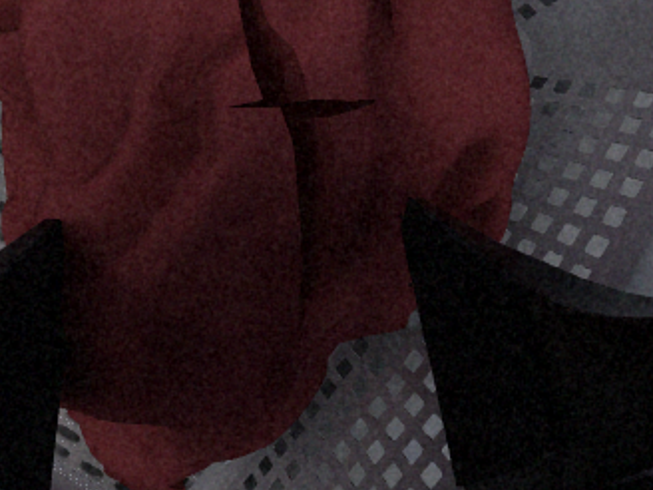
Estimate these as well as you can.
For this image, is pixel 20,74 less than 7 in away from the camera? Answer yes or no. Yes
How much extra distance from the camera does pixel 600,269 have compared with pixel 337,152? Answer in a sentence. Pixel 600,269 is 1.3 in farther back.
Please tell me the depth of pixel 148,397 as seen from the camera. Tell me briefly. 5.7 in or so.
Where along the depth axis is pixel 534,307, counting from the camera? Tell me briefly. Roughly 3.7 in from the viewpoint.
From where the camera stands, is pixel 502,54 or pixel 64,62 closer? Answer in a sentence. It's pixel 64,62.
